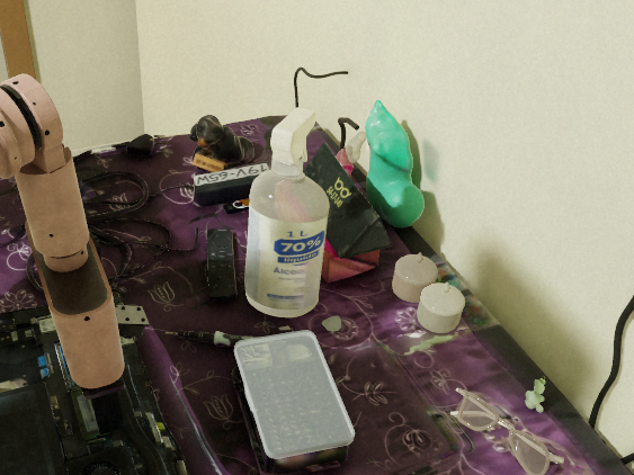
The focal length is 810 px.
Do you know how wide the tool box at (306, 400) is? Use centimeters. Roughly is fine. Just the number.
Answer: 11
whats closer to the camera the spray bottle at (286, 285) or the open black laptop at (14, 467)
Answer: open black laptop
Does the spray bottle at (286, 285) stretch wider than 15 centimeters?
Answer: Nope.
What distance is the tool box at (306, 400) from the camera at? Use centimeters. Roughly is fine. Just the number.
Answer: 84
